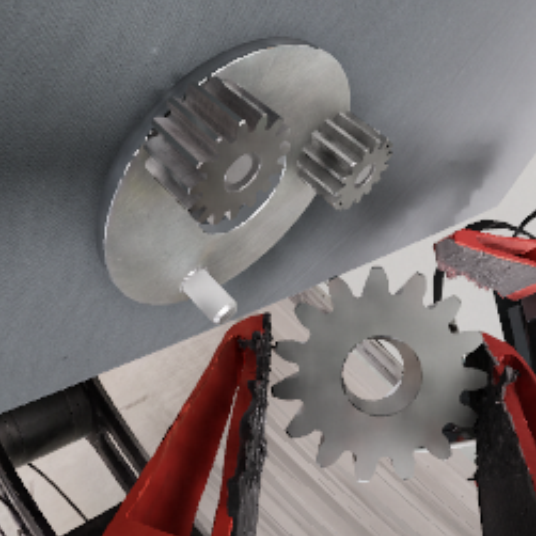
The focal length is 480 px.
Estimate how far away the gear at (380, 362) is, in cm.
9.2
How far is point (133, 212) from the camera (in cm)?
16.1
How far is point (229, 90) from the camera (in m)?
0.140
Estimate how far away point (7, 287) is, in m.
0.142
